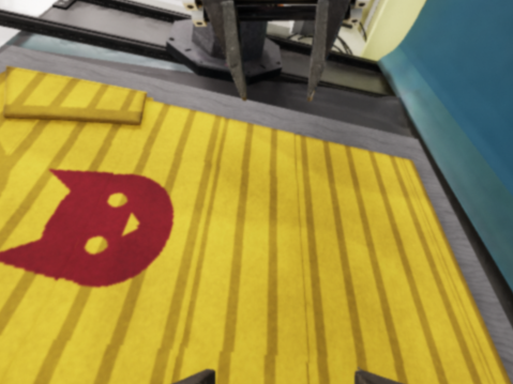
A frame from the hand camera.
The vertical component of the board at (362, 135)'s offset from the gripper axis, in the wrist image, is 12.5 centimeters up.
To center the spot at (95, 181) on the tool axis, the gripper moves 13.9 centimeters left and 7.2 centimeters up.
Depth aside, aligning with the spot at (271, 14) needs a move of 1.0 centimeters left and 21.9 centimeters up.
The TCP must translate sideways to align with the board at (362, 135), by 9.7 centimeters right.
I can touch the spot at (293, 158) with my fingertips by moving 1.1 centimeters right, 9.3 centimeters up and 20.1 centimeters forward.
